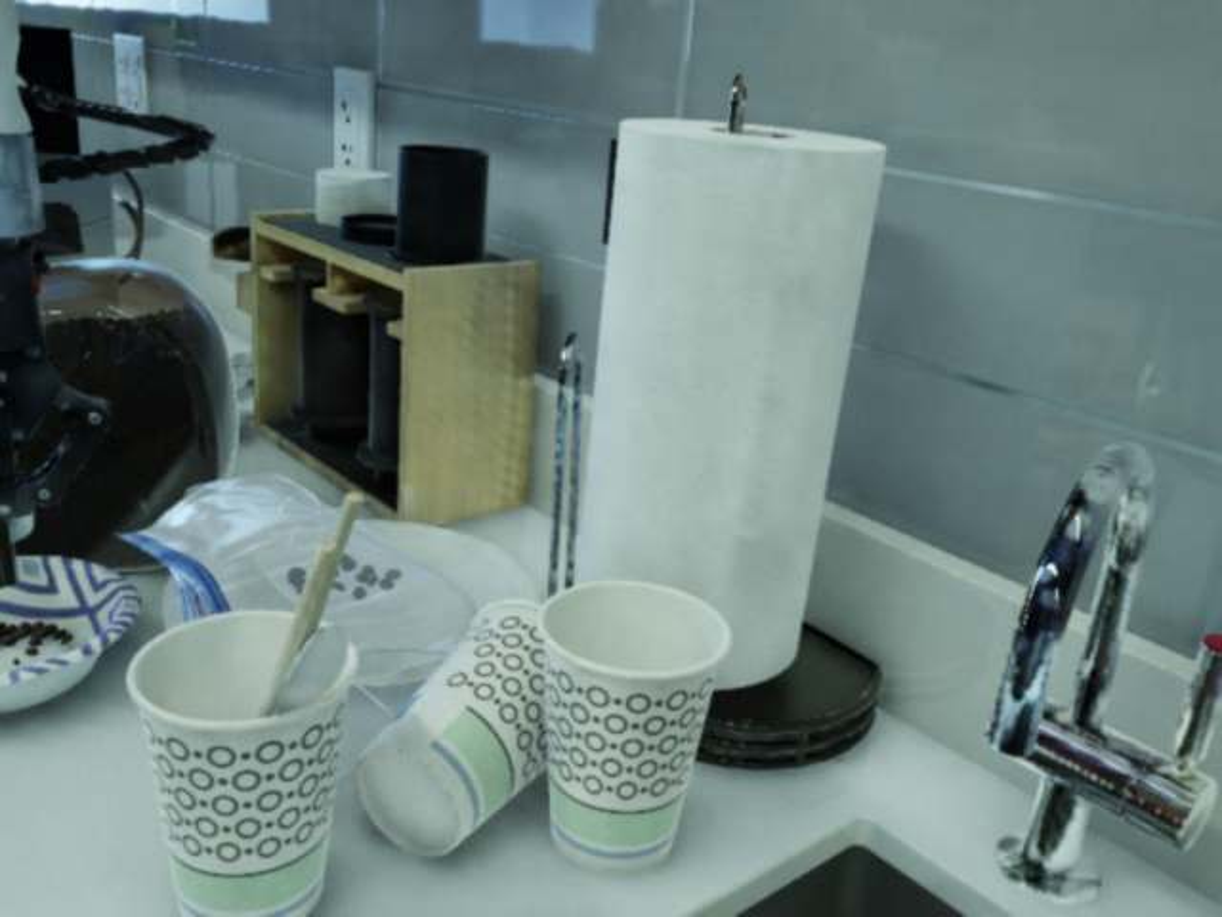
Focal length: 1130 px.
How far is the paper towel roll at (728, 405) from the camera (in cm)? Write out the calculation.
Actual size ~ 12.8 cm
Opposite edges: (593, 391), (838, 418)
Size in pixels = sqrt((838 - 593)**2 + (418 - 391)**2) = 246 px
Distance = focal length * actual size / size in pixels = 1130 * 12.8 / 246 = 58.8 cm
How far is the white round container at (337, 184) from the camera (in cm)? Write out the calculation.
Actual size ~ 6.2 cm
Opposite edges: (316, 197), (391, 197)
Size in pixels = 391 - 316 = 75 px
Distance = focal length * actual size / size in pixels = 1130 * 6.2 / 75 = 93.4 cm
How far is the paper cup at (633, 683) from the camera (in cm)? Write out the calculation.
Actual size ~ 13.5 cm
Opposite edges: (633, 580), (633, 870)
Size in pixels = 870 - 580 = 290 px
Distance = focal length * actual size / size in pixels = 1130 * 13.5 / 290 = 52.6 cm
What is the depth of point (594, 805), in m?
0.51
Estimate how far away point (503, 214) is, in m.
0.93
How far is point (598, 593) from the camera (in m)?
0.55
